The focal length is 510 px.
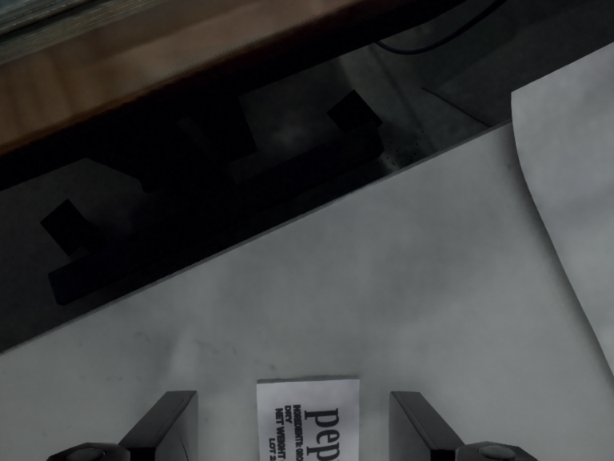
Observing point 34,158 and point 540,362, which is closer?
point 540,362

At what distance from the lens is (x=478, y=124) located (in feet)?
3.306

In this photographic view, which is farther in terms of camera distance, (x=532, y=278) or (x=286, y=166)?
(x=286, y=166)

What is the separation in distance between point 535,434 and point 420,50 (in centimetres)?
76.4

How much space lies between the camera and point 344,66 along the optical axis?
3.307 feet

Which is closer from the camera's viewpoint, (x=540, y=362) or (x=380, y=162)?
(x=540, y=362)

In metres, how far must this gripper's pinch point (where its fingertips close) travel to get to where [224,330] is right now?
0.031

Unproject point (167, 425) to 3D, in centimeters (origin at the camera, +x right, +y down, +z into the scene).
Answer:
(-2.5, 3.5, 9.1)

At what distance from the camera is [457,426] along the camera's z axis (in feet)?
0.431

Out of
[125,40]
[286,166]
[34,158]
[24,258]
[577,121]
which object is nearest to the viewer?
[577,121]

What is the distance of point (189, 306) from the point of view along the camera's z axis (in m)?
0.131

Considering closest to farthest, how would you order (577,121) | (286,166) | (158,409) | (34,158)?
(158,409)
(577,121)
(34,158)
(286,166)

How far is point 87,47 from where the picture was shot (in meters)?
0.235

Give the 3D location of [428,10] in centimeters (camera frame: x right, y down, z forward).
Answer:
(7.2, -13.1, 30.8)

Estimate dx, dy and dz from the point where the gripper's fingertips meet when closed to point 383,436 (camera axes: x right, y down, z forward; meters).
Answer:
(0.023, 0.005, 0.012)

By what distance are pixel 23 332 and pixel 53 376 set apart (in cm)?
98.7

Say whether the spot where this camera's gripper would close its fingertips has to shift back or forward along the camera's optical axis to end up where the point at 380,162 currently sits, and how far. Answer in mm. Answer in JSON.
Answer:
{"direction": "forward", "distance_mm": 883}

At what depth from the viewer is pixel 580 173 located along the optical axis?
0.127 metres

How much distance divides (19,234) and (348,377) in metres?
1.026

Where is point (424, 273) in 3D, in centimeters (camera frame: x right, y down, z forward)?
(3.0, 1.1, 13.3)

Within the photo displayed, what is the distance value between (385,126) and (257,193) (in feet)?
1.011

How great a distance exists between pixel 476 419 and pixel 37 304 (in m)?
1.023

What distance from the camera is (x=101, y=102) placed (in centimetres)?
23.4

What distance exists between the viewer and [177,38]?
236 mm

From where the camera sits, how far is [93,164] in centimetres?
99.2

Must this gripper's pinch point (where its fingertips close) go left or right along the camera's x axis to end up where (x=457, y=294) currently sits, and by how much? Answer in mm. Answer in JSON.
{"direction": "right", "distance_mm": 42}

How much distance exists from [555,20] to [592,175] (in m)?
1.062
